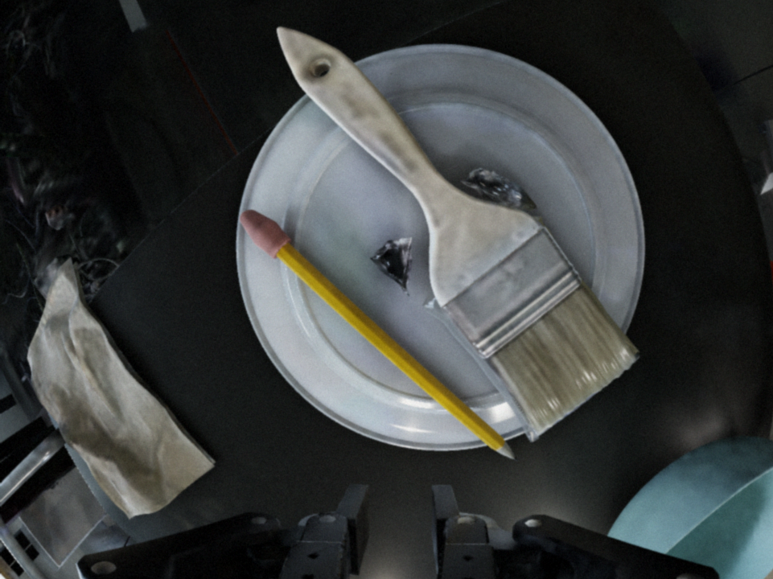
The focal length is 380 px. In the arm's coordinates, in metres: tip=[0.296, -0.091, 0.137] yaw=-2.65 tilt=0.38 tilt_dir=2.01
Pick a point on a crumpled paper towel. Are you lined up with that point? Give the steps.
Crumpled paper towel: pixel (121, 415)
Where the gripper would land: (405, 444)
Offset right in the picture ≈ -0.180 m
Offset up in the picture ≈ 0.003 m
Picture right, in the arm's axes = (cos(yaw), sin(yaw)) = (cos(-2.65), sin(-2.65)) = (-0.882, -0.472)
Picture up, in the arm's axes = (-sin(yaw), cos(yaw)) = (0.472, -0.882)
Move = offset right · picture right + offset up · picture up = -0.180 · (-0.882, -0.472) + 0.003 · (0.472, -0.882) = (0.160, 0.082) m
Goal = tip + move = (0.296, -0.091) + (0.160, 0.082) = (0.456, -0.009) m
Distance to move = √(0.160² + 0.082²) = 0.180 m
Lined up (within 0.02 m)? 0.180 ≥ 0.02, so no
